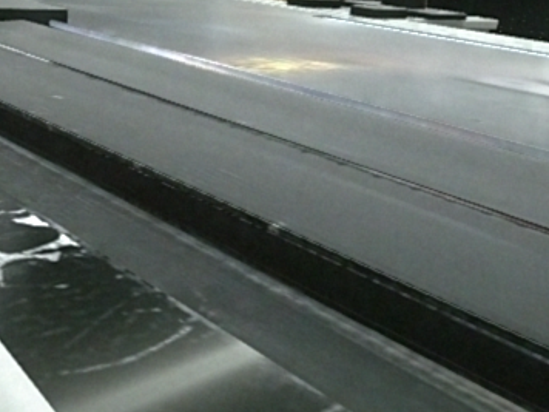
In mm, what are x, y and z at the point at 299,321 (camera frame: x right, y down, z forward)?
(5, 24, 162)

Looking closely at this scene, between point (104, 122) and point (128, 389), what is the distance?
148mm

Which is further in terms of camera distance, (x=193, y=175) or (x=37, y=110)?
(x=37, y=110)

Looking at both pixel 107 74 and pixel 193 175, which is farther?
pixel 107 74

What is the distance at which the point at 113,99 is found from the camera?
27.8 cm

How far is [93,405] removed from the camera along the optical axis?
0.10m

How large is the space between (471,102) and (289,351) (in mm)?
254

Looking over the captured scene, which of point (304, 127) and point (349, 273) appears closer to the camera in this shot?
point (349, 273)

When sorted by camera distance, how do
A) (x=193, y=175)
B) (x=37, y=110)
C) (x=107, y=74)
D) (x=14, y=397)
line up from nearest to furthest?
(x=14, y=397), (x=193, y=175), (x=37, y=110), (x=107, y=74)

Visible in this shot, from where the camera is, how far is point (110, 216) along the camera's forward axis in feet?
0.66

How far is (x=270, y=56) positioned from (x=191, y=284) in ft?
0.98

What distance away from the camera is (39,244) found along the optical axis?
0.501 ft

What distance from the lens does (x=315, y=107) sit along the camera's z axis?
296 millimetres

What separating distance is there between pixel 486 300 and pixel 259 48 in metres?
0.35

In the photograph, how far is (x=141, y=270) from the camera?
6.80 inches

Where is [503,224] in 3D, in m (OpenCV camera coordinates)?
(0.057, 0.004, 0.199)

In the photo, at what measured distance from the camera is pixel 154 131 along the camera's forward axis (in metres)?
0.24

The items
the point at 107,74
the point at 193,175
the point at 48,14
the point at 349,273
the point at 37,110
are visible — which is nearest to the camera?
the point at 349,273

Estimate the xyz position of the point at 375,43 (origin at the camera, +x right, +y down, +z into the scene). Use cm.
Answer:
(7.6, -12.4, 57.1)

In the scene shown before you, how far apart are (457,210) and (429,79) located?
0.24m

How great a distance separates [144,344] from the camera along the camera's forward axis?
0.12m

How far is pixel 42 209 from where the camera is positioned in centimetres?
19.9

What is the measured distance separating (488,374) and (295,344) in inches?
1.39
